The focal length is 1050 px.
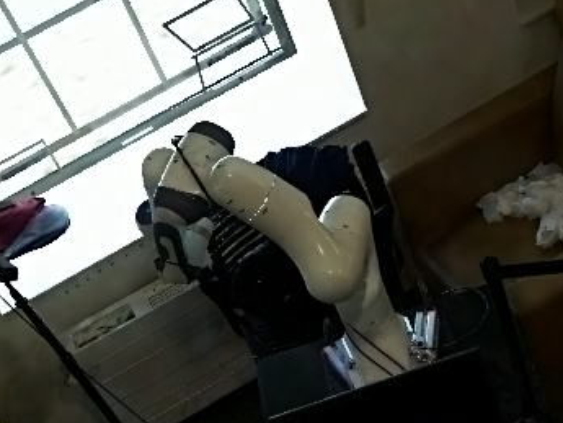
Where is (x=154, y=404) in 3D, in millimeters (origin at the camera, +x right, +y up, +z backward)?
(-391, -592, -3181)

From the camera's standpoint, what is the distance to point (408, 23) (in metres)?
3.02

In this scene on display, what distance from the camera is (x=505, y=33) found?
316.8 cm

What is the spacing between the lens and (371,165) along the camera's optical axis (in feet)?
9.22

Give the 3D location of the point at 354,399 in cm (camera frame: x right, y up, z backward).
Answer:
(13.1, -33.3, -184.4)

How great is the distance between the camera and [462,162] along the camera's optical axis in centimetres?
300.8

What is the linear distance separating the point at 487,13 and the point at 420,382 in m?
1.59

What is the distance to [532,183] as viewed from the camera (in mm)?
2900

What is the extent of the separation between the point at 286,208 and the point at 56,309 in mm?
1247

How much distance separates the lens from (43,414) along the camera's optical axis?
10.446 ft

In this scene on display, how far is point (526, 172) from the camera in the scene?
3.12m

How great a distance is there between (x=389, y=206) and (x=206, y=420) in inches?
39.89

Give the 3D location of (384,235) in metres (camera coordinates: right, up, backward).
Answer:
(0.275, -0.066, -2.808)

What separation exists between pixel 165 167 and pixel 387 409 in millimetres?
664

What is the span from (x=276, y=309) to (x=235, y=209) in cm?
91.7

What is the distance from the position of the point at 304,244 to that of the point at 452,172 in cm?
110.5

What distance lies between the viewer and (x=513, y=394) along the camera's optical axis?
218.9 centimetres

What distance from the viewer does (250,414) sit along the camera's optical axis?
131.19 inches
